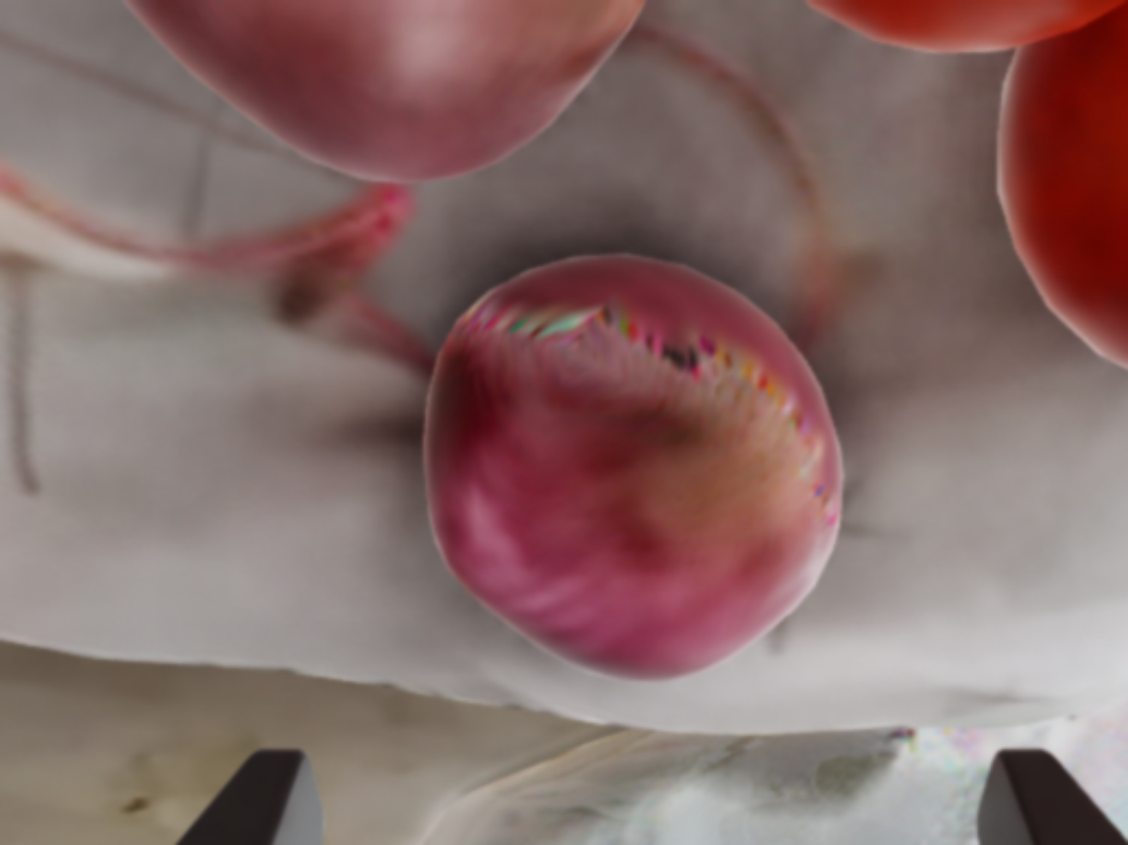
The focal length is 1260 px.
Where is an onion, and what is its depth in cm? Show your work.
Position in the image: (675, 422)
Edge pixels: (471, 306), (783, 618)
Size in the image = sqrt((783 - 471)^2 + (618 - 306)^2) = 441 px
Real size ≈ 4.4 cm
Distance = focal length * real size / size in the image = 1260 * 4.4 / 441 = 12.6 cm
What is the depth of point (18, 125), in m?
0.113
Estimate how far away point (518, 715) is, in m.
0.218
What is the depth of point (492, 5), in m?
0.070
